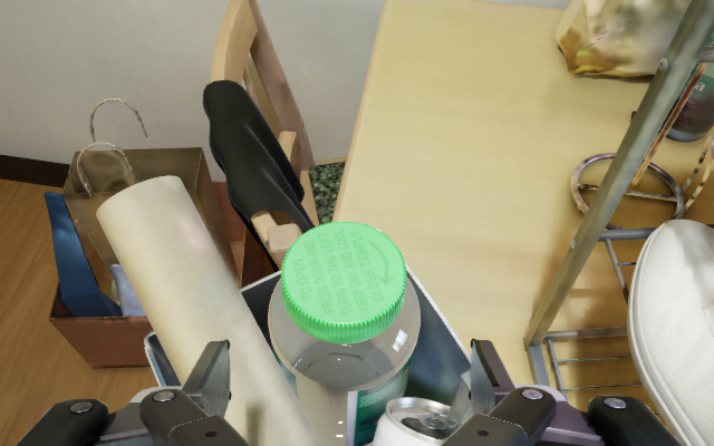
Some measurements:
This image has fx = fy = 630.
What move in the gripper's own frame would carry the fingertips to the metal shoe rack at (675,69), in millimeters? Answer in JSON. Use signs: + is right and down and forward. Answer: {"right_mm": 189, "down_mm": -101, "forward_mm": 182}
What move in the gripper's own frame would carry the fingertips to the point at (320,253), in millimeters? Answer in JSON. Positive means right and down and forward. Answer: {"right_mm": -15, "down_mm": -12, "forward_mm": 93}
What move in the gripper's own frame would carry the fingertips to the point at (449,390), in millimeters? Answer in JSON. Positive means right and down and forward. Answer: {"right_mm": 56, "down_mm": 81, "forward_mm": 141}
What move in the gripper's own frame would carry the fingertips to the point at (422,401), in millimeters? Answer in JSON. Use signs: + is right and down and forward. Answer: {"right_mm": 40, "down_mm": 86, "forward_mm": 137}
